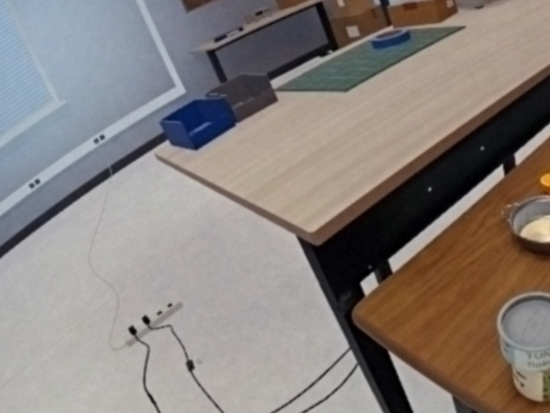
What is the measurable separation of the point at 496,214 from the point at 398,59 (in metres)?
0.544

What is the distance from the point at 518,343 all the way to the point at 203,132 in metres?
0.805

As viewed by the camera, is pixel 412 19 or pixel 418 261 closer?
pixel 418 261

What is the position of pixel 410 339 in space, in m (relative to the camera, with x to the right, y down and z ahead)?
(0.147, 0.146, 0.476)

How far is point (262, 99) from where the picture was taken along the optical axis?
3.452 ft

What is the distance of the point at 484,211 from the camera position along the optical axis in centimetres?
60.5

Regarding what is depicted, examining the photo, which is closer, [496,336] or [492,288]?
[496,336]

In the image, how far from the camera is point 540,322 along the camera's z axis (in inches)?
12.87

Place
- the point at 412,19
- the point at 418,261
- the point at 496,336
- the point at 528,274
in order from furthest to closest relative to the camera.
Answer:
the point at 412,19 > the point at 418,261 > the point at 528,274 > the point at 496,336

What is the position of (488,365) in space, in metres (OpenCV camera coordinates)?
(0.208, 0.156, 0.401)

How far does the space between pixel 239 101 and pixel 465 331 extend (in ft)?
2.969

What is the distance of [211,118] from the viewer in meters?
1.117

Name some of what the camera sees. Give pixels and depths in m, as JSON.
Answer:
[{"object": "silver metal pot", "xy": [534, 221], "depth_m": 0.541}]

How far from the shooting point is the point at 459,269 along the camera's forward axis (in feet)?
1.749

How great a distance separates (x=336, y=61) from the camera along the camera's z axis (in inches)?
46.99

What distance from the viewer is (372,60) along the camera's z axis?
1071 millimetres

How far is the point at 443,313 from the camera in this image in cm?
48.5

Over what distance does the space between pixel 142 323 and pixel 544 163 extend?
1844 mm
